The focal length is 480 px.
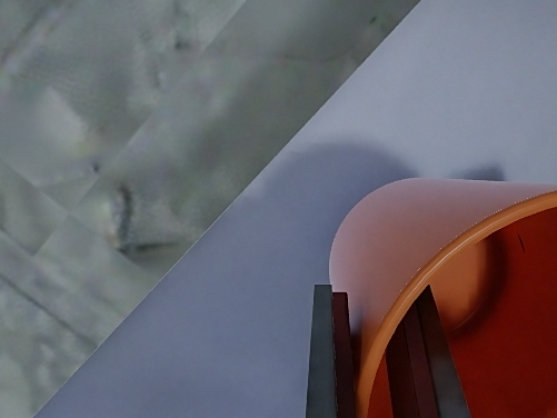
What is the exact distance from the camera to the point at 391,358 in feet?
0.323

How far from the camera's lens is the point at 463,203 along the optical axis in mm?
92

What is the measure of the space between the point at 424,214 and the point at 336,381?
43 mm

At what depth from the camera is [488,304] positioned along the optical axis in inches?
7.00

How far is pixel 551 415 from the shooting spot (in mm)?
126

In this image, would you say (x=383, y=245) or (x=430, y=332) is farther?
(x=383, y=245)

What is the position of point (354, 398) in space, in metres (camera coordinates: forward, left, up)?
(0.076, -0.012, -0.031)

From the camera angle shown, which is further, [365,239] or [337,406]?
[365,239]

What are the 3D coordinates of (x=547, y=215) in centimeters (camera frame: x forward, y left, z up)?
(12.9, -7.5, -0.2)

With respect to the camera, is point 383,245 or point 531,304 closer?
point 383,245

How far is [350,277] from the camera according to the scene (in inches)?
4.67

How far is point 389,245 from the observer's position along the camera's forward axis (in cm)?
10.2

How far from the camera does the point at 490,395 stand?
0.476 feet

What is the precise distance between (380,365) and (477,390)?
0.105 feet

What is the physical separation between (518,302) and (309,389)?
0.118 metres

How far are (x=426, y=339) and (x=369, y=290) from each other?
1.6 cm

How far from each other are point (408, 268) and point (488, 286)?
0.114m

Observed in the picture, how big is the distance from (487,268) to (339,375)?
0.394ft

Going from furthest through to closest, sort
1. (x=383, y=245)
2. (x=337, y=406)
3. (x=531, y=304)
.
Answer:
1. (x=531, y=304)
2. (x=383, y=245)
3. (x=337, y=406)

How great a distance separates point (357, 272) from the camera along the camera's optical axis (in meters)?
0.113

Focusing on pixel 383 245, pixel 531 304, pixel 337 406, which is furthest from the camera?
pixel 531 304

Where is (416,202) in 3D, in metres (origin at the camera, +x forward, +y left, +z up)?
(0.116, -0.034, 0.001)

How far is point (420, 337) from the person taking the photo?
84mm
